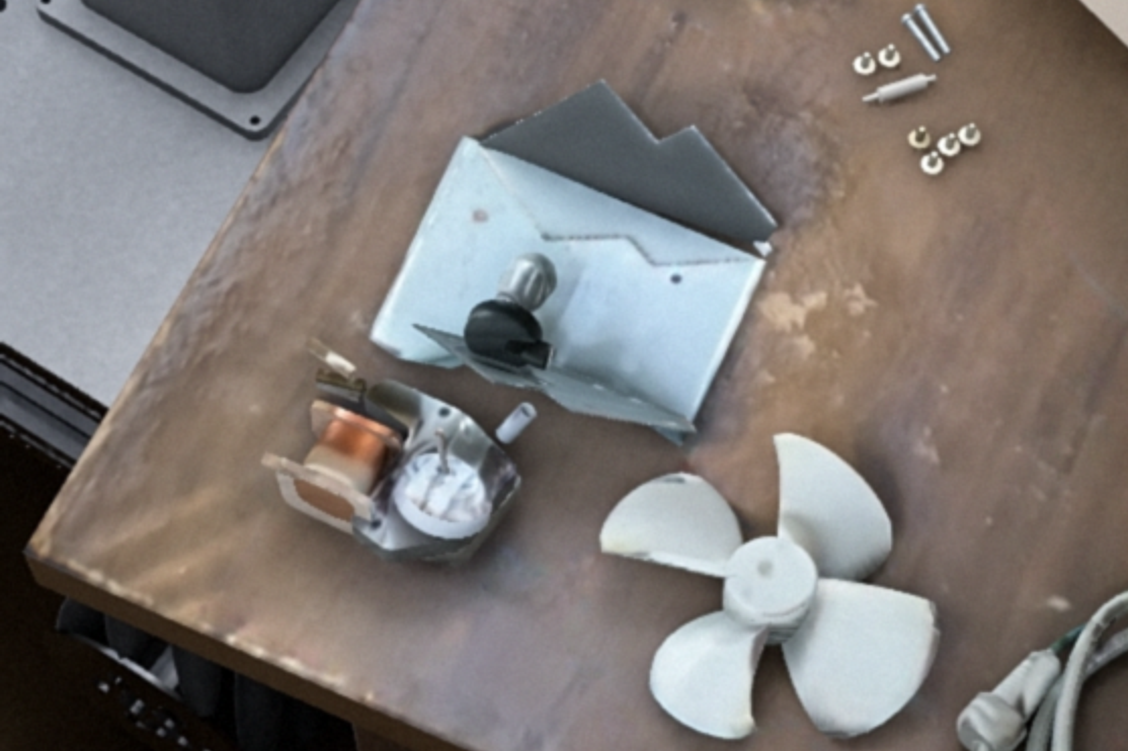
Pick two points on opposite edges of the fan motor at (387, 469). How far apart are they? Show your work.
True span ~ 5.9 cm
Endpoints: (354, 537), (424, 394)
Span in pixels = sqrt((424 - 354)**2 + (537 - 394)**2) = 159 px
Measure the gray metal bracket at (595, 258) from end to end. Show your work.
True span ~ 13.1 cm
Endpoints: (435, 191), (741, 320)
Span in pixels = sqrt((741 - 435)**2 + (320 - 191)**2) = 332 px
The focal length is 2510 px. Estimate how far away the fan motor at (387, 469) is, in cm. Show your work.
Depth = focal length * true span / span in pixels = 2510 * 5.9 / 159 = 93.1 cm
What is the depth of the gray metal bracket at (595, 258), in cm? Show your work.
Depth = focal length * true span / span in pixels = 2510 * 13.1 / 332 = 99.0 cm
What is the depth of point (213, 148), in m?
1.516
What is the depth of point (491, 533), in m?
0.921
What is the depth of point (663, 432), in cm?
93.9
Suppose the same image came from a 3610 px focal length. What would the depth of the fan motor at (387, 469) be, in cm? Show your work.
Depth = focal length * true span / span in pixels = 3610 * 5.9 / 159 = 134.0 cm
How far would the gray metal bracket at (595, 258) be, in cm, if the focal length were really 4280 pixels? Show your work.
Depth = focal length * true span / span in pixels = 4280 * 13.1 / 332 = 168.9 cm
